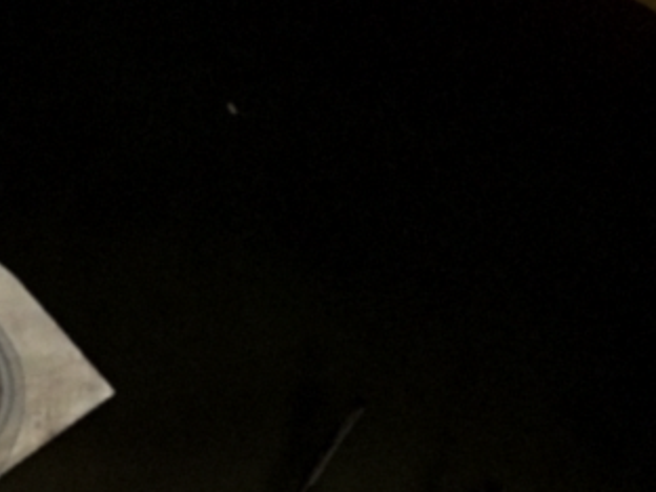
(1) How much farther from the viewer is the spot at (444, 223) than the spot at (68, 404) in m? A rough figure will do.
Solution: 0.09 m
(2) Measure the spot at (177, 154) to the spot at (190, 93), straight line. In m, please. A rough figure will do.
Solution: 0.04 m
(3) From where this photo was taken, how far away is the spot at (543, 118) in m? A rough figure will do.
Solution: 0.53 m
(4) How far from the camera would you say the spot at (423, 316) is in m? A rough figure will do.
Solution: 0.48 m
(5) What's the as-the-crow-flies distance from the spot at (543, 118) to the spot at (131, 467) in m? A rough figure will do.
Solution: 0.37 m
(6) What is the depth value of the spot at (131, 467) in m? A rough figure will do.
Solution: 0.41 m
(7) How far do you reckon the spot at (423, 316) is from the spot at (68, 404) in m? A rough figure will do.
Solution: 0.22 m
